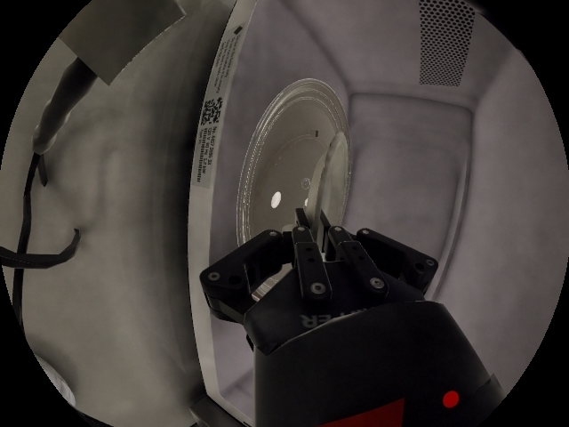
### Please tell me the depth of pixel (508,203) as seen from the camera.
3.8 inches

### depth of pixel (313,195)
5.9 inches

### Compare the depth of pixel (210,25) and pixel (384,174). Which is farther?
pixel (384,174)

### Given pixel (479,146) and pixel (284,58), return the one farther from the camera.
pixel (479,146)

